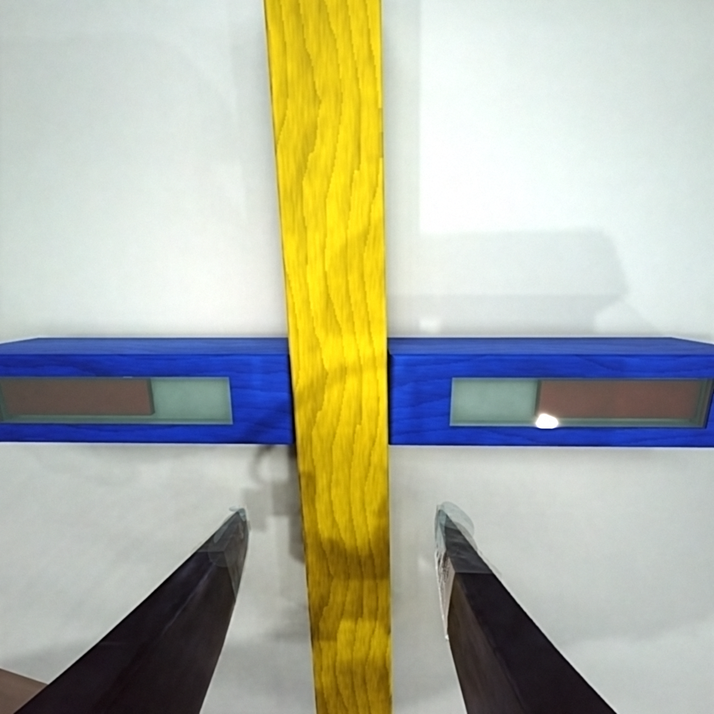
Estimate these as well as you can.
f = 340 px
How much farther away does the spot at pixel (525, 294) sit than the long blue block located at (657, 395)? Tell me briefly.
Looks like 0.030 metres.

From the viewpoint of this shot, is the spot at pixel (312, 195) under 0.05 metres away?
No.

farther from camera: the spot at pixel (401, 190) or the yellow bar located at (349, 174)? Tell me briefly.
The spot at pixel (401, 190) is more distant.

